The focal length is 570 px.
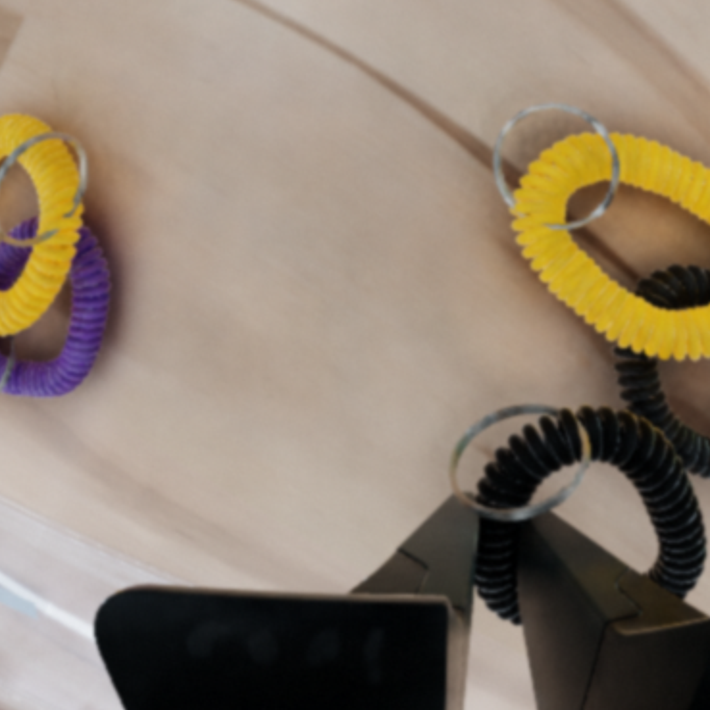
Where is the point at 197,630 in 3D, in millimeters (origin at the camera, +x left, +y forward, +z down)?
(12, 38, 19)

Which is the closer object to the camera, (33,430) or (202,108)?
(202,108)

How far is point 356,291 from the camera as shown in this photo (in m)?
0.128

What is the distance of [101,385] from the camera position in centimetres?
14.8

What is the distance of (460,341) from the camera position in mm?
128

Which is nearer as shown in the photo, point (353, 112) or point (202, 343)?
point (353, 112)

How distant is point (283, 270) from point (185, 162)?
0.114 feet

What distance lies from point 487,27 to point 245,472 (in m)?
0.122

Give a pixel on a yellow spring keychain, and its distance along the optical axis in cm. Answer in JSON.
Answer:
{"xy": [68, 195], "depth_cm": 11.6}

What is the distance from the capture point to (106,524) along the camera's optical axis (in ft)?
0.545

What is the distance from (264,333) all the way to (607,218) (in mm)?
81

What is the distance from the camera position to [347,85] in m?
0.113

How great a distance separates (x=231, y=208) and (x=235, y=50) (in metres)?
0.036

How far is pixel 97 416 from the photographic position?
15.1 centimetres

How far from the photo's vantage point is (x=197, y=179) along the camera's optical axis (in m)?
0.125

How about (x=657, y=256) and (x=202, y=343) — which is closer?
(x=657, y=256)

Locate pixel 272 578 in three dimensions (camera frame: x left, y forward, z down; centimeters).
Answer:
(2.7, 16.3, 6.6)

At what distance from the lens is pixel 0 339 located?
0.148m

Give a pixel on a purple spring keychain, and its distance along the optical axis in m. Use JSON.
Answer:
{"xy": [74, 355], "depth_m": 0.134}
